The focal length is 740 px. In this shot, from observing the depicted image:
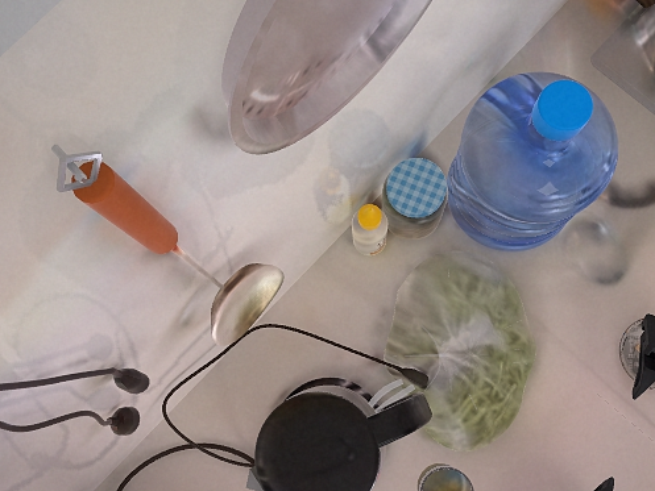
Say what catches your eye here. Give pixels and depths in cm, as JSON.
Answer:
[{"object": "black power cord", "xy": [415, 377], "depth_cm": 98.3}, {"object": "black electric kettle", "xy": [324, 453], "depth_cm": 77.4}, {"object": "metal wok spatula", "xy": [233, 306], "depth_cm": 76.9}]

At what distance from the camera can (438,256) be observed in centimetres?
106.2

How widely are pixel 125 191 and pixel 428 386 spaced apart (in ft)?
2.195

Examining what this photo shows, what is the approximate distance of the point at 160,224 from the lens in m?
0.476

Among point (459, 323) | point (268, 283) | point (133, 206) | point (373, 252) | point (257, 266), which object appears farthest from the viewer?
point (373, 252)

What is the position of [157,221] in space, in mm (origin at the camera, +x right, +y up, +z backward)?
(-108, 15, -470)

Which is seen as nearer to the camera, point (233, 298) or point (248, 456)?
point (233, 298)

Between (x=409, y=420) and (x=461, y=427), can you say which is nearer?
(x=409, y=420)

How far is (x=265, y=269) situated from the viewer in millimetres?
758

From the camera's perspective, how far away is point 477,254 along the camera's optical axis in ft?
3.456

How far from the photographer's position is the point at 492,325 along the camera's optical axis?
38.94 inches

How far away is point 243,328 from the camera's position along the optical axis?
804 mm

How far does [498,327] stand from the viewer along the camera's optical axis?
3.283ft

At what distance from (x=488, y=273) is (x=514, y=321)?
0.250ft

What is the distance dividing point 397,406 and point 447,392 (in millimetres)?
202

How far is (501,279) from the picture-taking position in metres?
1.041

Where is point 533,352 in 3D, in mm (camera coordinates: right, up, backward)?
(284, -148, -1023)

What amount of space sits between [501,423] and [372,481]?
0.982ft
